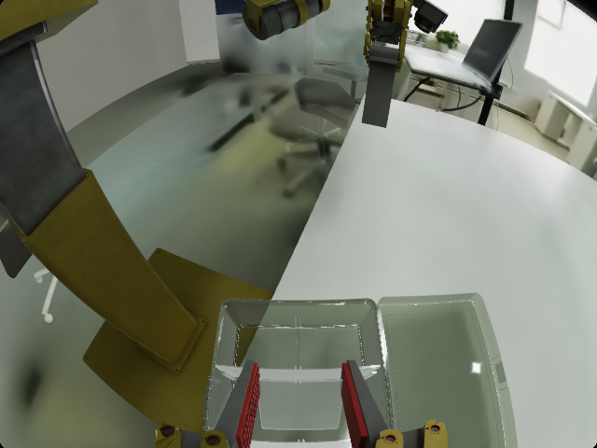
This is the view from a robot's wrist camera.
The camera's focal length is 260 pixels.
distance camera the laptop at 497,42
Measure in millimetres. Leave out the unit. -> 478
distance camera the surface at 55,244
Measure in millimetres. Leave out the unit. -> 224
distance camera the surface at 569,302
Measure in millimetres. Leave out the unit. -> 198
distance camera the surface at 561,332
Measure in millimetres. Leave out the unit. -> 174
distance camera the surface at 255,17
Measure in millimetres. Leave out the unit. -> 307
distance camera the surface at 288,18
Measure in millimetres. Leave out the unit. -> 323
